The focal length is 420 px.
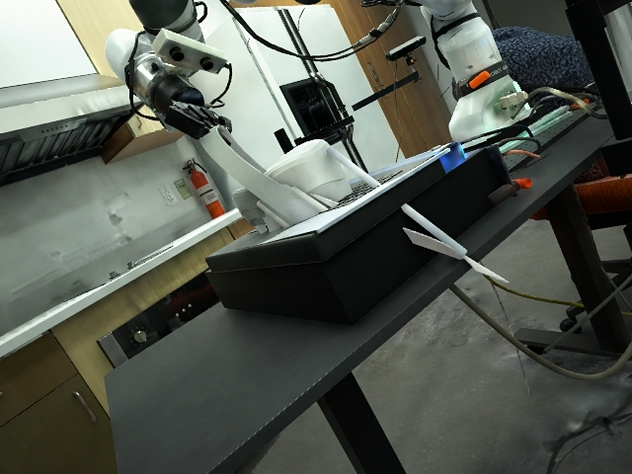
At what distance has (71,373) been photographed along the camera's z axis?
4.158 ft

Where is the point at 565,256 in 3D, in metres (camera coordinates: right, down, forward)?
(0.675, 0.052, 1.146)

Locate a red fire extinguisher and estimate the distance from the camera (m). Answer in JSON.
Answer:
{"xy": [211, 206], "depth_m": 2.411}

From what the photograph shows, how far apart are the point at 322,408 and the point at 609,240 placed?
1.79m

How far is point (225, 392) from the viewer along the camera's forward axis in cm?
50.0

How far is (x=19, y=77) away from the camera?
160.5 centimetres

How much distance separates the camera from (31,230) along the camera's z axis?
5.980ft

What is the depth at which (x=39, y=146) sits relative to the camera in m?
1.73

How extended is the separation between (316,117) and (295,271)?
184.4 centimetres

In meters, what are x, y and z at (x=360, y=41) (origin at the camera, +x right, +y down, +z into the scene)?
(0.086, -0.374, 0.813)

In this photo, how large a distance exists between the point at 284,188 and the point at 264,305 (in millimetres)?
202

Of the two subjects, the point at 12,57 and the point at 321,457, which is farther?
the point at 12,57

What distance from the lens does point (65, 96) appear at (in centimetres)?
148.2

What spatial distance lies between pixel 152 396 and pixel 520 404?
112.8cm

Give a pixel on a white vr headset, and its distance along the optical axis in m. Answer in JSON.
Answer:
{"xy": [309, 192], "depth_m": 0.594}

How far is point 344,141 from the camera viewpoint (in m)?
2.27

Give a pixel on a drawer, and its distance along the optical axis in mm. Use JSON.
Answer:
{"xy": [26, 384], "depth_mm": 1183}

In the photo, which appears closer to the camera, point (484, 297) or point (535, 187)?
point (535, 187)

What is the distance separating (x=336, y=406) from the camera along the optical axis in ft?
2.33

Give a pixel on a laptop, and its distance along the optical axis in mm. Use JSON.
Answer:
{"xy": [289, 247], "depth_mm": 505}

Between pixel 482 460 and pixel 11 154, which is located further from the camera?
pixel 11 154
